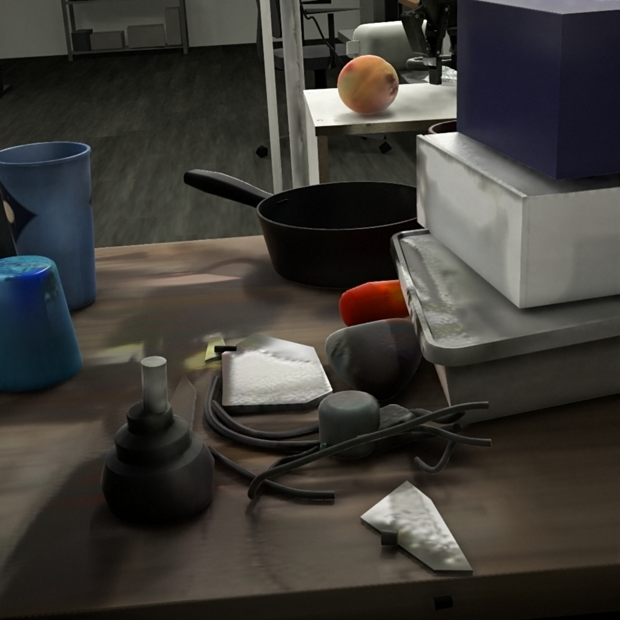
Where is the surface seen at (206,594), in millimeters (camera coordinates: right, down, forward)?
(-52, 143, 527)

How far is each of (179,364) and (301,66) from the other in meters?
1.029

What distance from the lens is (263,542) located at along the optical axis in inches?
22.34

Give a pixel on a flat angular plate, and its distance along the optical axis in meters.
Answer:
(418, 532), 0.564 meters

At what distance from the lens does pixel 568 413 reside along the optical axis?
69.1 centimetres

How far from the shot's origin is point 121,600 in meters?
0.526

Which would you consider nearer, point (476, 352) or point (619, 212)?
point (476, 352)

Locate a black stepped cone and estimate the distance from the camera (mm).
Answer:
(158,476), 580 mm

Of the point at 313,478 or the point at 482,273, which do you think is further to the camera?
the point at 482,273

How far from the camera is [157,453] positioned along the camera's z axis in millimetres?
582

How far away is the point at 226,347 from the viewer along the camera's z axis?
80.7cm

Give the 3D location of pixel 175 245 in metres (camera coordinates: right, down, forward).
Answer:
(-0.141, -0.068, 1.096)

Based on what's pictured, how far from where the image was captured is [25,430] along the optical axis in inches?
27.93

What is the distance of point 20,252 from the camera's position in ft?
2.977

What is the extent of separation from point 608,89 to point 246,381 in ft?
1.045

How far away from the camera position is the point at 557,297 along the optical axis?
0.689 m

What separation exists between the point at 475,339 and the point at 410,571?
0.562 ft

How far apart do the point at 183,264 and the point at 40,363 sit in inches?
11.36

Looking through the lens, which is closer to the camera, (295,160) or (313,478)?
(313,478)
